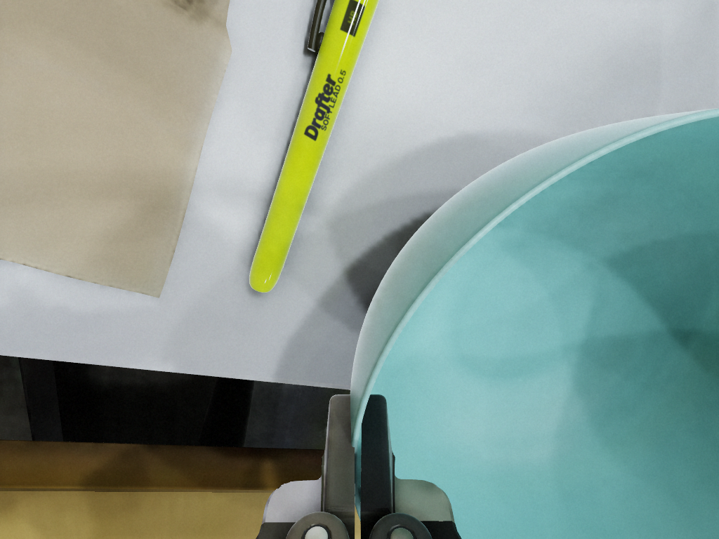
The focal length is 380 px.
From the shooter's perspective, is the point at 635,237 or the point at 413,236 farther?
the point at 635,237

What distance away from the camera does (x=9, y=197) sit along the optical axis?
12.4cm

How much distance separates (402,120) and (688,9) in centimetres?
11.2

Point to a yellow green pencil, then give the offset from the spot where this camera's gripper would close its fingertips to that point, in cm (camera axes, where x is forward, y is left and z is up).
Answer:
[309,148], offset (1.2, 1.7, 8.6)

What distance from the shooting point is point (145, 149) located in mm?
126

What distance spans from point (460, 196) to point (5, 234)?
0.152 metres

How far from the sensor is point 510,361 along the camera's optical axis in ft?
0.570

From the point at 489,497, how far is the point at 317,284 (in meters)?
0.119

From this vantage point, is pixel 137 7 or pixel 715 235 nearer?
pixel 137 7

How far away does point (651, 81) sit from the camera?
0.146 meters

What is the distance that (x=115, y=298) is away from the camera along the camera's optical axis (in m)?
0.150

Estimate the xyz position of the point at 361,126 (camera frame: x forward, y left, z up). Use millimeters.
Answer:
(137, -1, 52)

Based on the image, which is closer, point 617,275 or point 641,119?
point 641,119

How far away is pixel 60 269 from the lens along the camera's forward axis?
13.9 centimetres

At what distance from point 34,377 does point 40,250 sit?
1.002 metres

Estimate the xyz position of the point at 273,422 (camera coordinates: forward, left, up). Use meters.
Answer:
(1.114, 0.256, -0.454)

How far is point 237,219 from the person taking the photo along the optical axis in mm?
144

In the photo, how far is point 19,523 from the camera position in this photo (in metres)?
0.198
